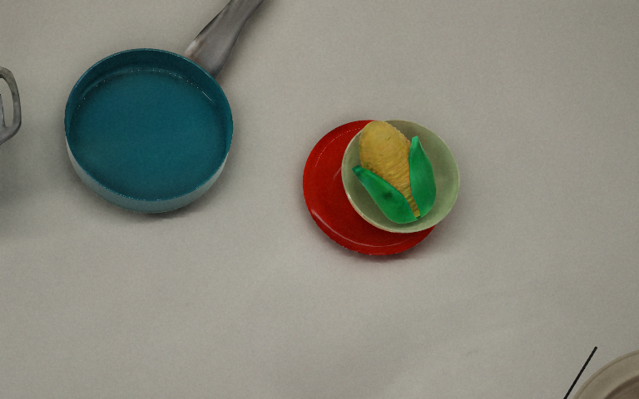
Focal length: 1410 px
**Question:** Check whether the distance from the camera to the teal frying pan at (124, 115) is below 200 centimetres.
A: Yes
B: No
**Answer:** A: Yes

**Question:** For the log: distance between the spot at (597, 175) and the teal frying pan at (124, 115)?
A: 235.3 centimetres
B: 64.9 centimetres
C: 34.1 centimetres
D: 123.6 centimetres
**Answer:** C: 34.1 centimetres

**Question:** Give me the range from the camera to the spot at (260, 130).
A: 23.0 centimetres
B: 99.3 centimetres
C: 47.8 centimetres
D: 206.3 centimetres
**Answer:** B: 99.3 centimetres

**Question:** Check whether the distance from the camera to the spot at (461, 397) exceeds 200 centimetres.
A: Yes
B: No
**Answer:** B: No

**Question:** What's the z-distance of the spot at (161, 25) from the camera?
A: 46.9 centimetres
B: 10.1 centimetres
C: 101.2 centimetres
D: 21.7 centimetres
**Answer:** C: 101.2 centimetres

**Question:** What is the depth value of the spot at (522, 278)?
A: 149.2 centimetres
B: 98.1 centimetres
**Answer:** B: 98.1 centimetres

